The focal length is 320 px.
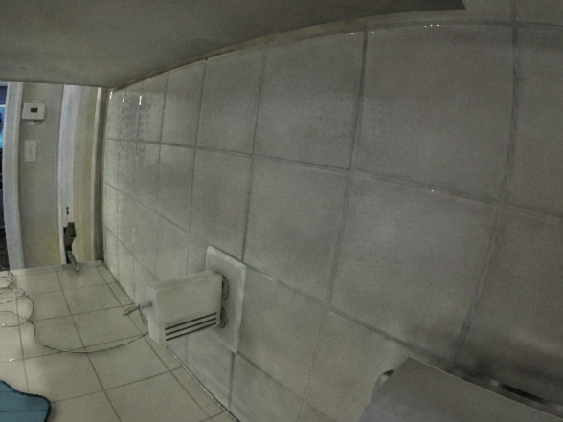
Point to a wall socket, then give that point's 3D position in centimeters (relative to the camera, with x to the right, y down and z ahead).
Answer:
[235, 290], at (-4.8, 8.4, 32.5)

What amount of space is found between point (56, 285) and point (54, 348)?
0.247 meters

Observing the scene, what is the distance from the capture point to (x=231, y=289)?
1.081 feet

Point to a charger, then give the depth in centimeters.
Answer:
[185,299], 30.1 centimeters

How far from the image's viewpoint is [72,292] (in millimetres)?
573

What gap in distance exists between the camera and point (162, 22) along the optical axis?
0.249 metres

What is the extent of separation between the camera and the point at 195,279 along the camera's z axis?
311 millimetres

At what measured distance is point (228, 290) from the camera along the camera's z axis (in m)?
0.333

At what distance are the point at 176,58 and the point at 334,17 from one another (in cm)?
26.1

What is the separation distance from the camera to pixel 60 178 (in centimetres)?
132.1

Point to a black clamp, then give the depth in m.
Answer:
(68, 237), 0.663 m

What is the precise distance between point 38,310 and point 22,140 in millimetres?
1226

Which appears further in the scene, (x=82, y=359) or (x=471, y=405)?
(x=82, y=359)

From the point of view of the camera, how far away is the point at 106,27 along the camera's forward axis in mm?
251

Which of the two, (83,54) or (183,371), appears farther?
(183,371)

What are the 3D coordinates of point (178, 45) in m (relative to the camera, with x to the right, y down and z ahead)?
(-0.119, -0.195, 0.325)

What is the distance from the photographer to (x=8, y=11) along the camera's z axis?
16.6cm

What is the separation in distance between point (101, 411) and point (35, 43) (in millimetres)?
478

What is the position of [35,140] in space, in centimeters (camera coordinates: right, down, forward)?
(-124.1, -36.2, 124.4)
